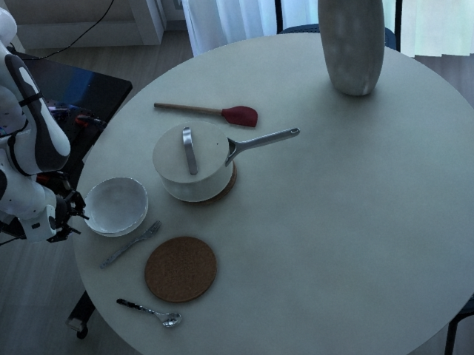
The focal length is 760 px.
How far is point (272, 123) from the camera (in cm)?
212.4
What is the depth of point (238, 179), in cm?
203.1
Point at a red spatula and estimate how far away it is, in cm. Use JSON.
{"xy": [235, 113], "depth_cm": 215.3}
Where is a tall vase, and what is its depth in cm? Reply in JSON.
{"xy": [361, 44], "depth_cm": 194.3}
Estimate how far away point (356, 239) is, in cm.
186.4
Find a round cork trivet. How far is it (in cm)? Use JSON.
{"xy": [192, 266], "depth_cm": 188.3}
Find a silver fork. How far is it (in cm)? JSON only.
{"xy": [147, 234], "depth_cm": 197.2}
